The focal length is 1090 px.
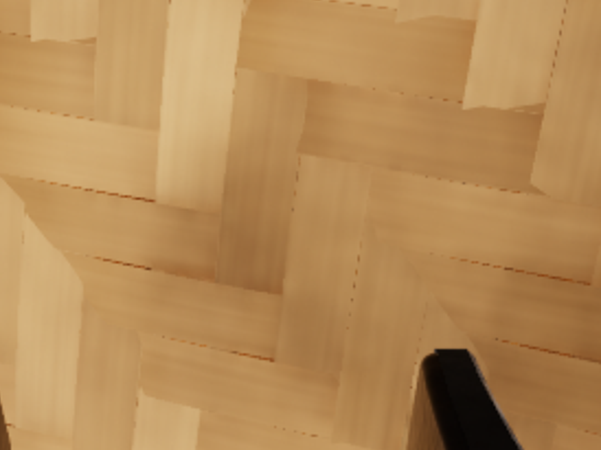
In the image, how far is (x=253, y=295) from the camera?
18.0 centimetres

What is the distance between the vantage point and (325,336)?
179 mm

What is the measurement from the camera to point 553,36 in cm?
16.0

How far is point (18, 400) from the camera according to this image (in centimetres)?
19.5

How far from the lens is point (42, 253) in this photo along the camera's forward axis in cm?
18.8

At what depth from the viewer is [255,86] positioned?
0.173 m

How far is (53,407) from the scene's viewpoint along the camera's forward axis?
19.5 centimetres

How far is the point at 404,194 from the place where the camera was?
0.171 meters

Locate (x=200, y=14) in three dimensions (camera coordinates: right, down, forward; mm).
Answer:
(-16, -32, 172)

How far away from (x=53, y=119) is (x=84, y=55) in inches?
0.47

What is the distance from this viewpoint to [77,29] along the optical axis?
0.178 meters

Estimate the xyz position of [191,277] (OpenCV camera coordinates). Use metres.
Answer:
(-0.018, 0.009, 0.184)

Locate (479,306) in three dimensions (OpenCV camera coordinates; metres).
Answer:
(0.028, 0.013, 0.171)

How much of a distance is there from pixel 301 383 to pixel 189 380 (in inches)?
0.79
